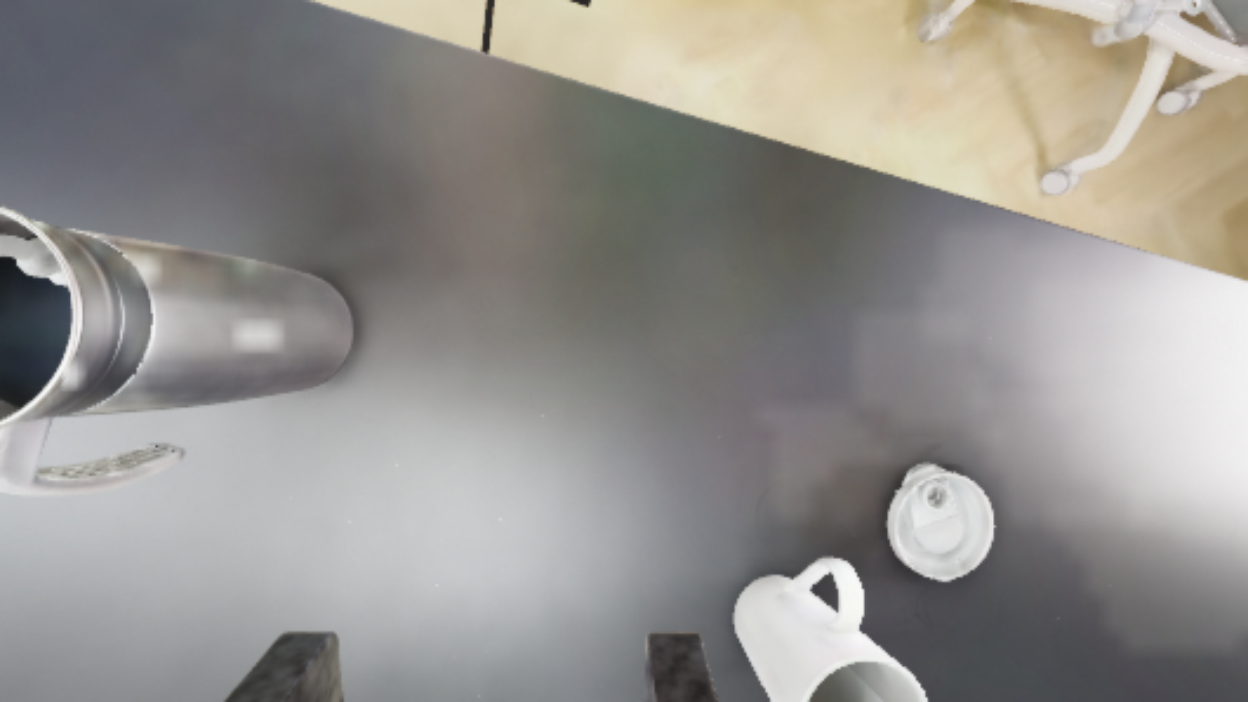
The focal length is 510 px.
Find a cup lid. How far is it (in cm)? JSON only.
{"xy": [933, 521], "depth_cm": 43.0}
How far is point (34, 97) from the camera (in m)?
0.40
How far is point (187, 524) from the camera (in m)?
0.40
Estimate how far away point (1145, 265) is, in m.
0.46
